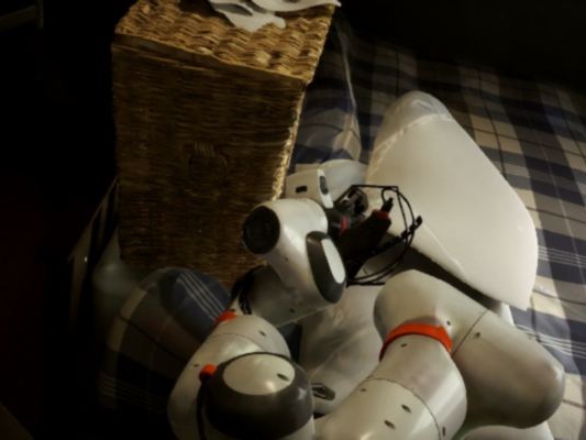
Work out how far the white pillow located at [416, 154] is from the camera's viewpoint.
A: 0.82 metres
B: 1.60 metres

B

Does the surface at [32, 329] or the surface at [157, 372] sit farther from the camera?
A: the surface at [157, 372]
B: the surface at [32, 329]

B

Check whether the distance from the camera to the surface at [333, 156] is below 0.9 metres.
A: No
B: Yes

A

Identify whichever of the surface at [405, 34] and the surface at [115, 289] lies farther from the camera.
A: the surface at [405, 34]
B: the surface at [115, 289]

A

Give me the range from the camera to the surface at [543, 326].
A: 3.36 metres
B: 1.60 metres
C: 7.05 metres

B

